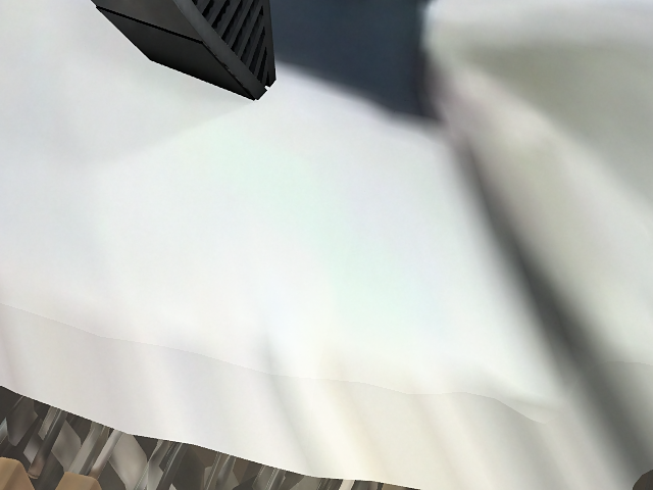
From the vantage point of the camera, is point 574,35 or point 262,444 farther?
point 574,35

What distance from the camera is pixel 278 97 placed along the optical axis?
17.9 centimetres

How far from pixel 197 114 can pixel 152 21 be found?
1.9 cm

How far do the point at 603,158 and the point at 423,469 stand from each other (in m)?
0.057

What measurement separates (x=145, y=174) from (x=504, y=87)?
64mm

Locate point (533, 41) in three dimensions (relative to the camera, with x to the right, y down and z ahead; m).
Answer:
(0.037, -0.036, 0.180)

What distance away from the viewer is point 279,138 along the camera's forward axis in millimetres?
173

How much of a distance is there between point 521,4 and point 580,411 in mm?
83

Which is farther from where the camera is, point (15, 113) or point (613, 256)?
point (15, 113)

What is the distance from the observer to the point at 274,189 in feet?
0.551

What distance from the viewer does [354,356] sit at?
15.3 cm

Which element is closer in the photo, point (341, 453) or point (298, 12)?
point (341, 453)

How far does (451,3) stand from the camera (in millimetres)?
194

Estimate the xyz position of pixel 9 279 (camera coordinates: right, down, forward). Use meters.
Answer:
(-0.054, 0.006, 0.172)

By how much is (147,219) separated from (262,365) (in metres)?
0.034

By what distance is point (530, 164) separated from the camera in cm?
16.0

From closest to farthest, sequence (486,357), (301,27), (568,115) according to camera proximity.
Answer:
1. (486,357)
2. (568,115)
3. (301,27)

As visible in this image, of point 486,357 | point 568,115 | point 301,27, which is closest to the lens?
point 486,357

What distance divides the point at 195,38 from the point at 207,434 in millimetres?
64

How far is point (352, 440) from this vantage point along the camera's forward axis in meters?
0.152

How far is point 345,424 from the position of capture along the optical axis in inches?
6.00

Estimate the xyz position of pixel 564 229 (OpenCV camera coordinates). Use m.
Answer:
(0.037, -0.002, 0.154)

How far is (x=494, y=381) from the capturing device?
0.473 ft
